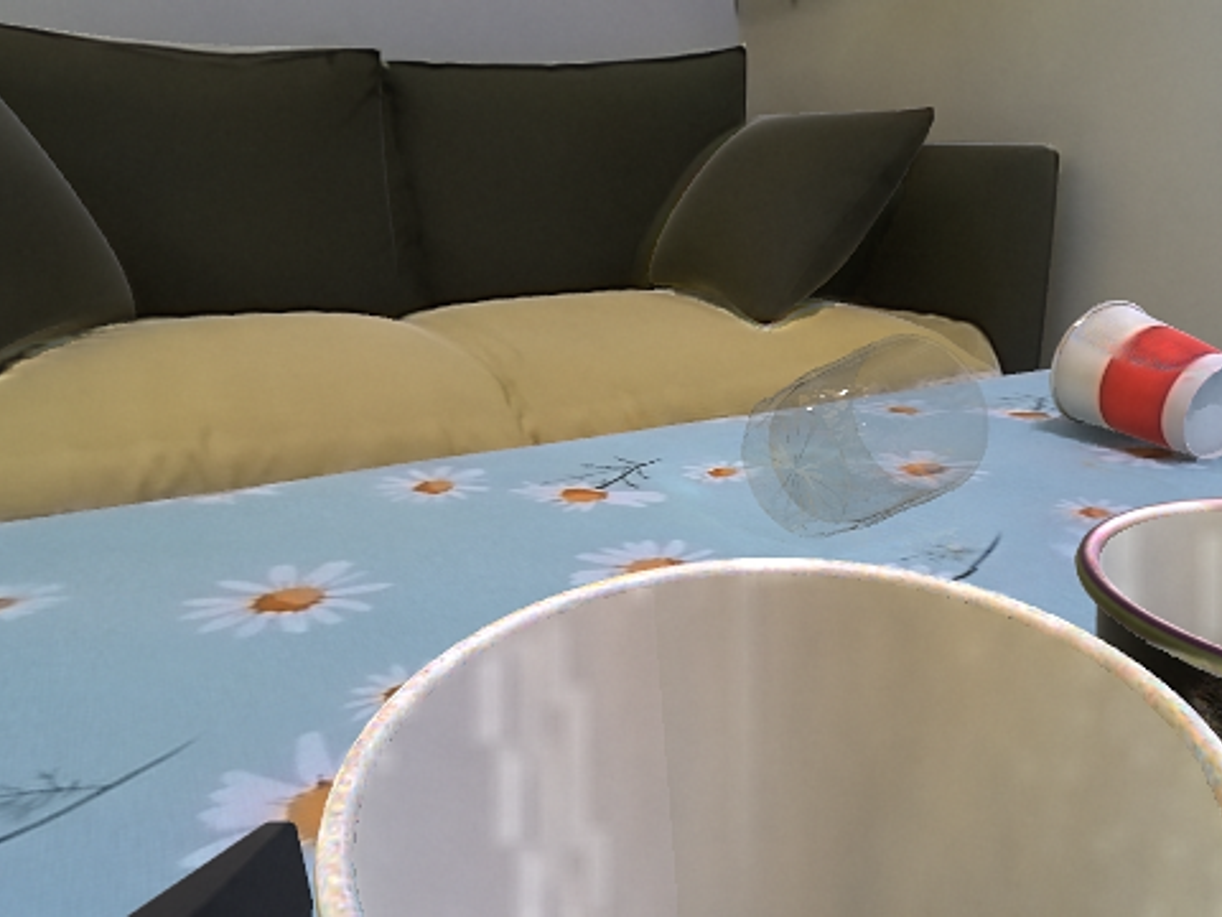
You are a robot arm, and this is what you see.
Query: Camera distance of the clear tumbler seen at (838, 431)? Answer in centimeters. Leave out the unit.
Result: 38.1
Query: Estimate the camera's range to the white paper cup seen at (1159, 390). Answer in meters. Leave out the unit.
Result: 0.512
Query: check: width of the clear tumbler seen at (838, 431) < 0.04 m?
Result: No.
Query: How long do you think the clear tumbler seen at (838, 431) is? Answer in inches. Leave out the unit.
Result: 4.4
